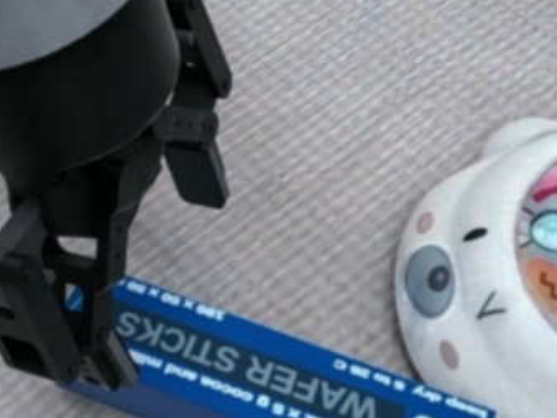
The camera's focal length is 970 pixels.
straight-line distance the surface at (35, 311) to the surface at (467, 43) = 414 millimeters
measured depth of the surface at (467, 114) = 602 millimeters
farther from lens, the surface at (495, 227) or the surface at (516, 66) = The surface at (516, 66)
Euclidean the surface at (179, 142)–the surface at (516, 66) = 302 millimeters
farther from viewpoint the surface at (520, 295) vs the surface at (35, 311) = The surface at (520, 295)
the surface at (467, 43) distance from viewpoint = 635 millimeters
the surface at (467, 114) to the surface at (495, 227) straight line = 124 millimeters
